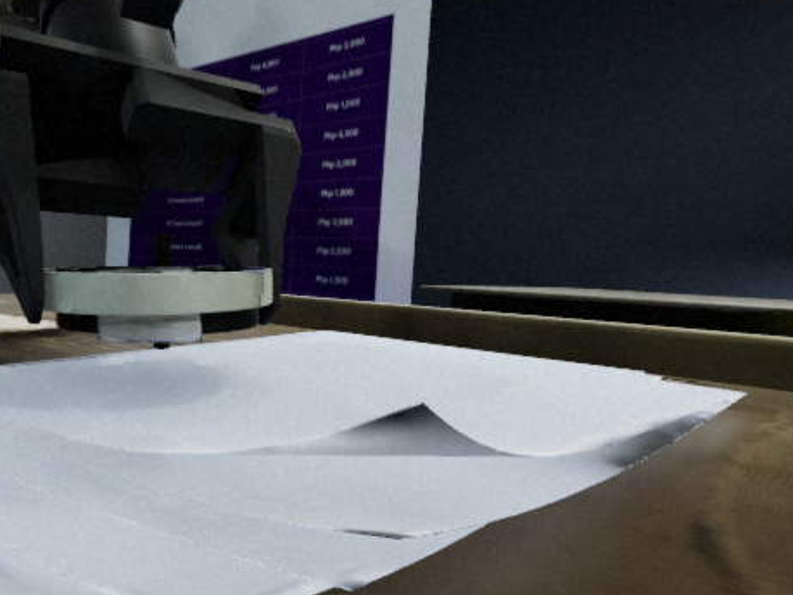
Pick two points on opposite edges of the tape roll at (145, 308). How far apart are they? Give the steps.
Actual size ≈ 4.2 cm
Edge pixels: (158, 233), (158, 348)
Size in pixels = 348 - 233 = 115 px
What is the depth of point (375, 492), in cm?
10.7
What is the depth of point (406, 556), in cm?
8.3
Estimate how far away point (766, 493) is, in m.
0.150
